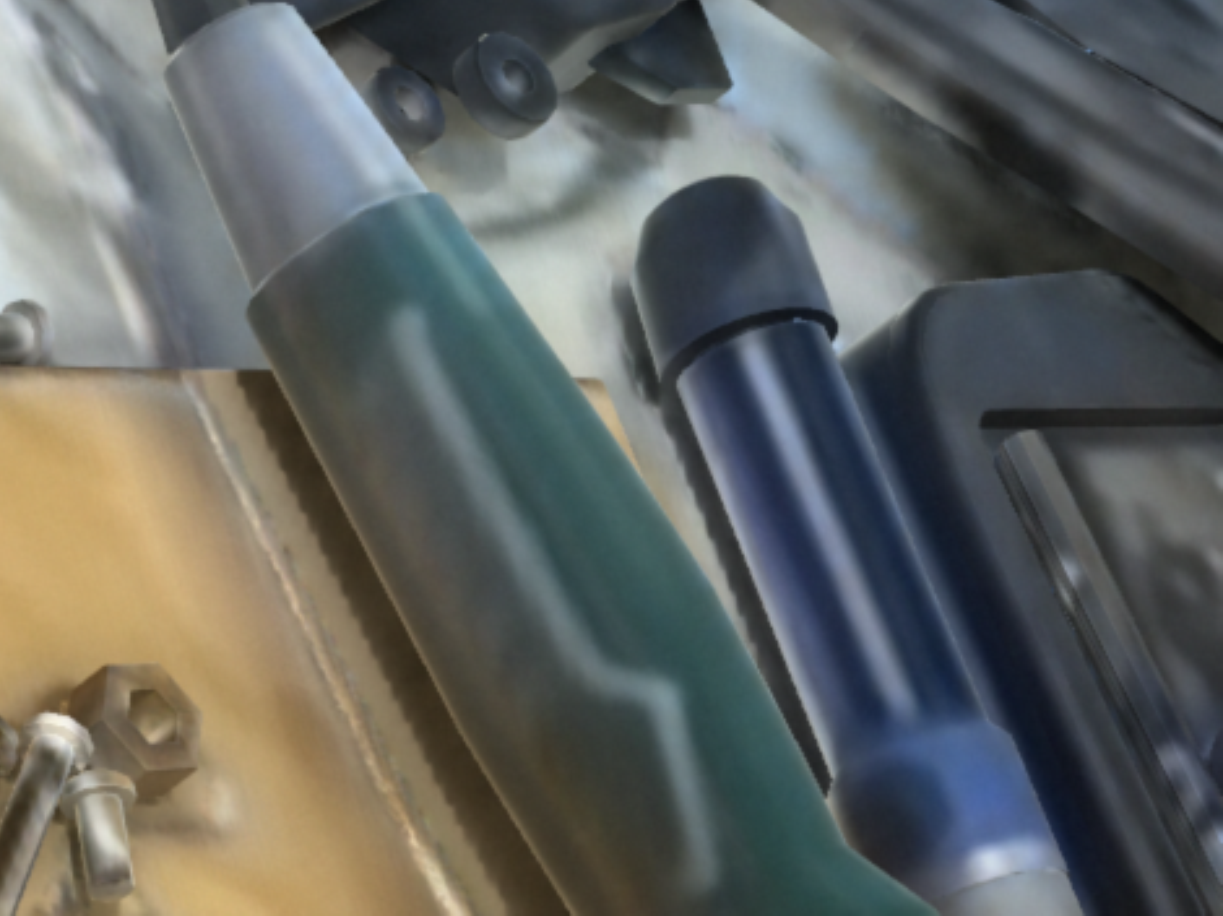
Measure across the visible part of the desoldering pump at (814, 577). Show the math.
Physical size: about 1.6 cm
Endpoints: (762, 599), (910, 538)
Apparent size = sqrt((910 - 762)^2 + (599 - 538)^2) = 160 px
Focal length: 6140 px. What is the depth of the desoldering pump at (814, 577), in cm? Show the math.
Distance from the camera = focal length * physical size / apparent size = 6140 * 1.6 / 160 = 61.4 cm
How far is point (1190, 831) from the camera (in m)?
0.603
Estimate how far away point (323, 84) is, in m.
0.558
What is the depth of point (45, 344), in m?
0.551
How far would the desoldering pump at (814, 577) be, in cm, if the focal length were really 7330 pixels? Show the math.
Distance from the camera = focal length * physical size / apparent size = 7330 * 1.6 / 160 = 73.3 cm
